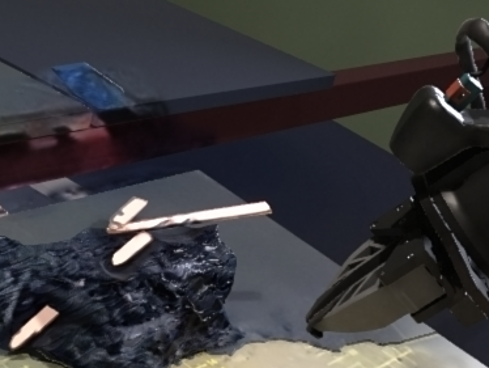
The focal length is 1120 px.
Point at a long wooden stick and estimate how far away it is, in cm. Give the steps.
Position in the image: (222, 215)
Endpoints: (107, 230), (269, 207)
Apparent size = sqrt((269 - 107)**2 + (230 - 207)**2) = 164 px
True size ~ 10.9 cm
Depth = focal length * true size / apparent size = 1120 * 10.9 / 164 = 74.4 cm
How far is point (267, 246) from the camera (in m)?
0.844
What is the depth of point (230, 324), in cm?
71.6
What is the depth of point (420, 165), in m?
0.594
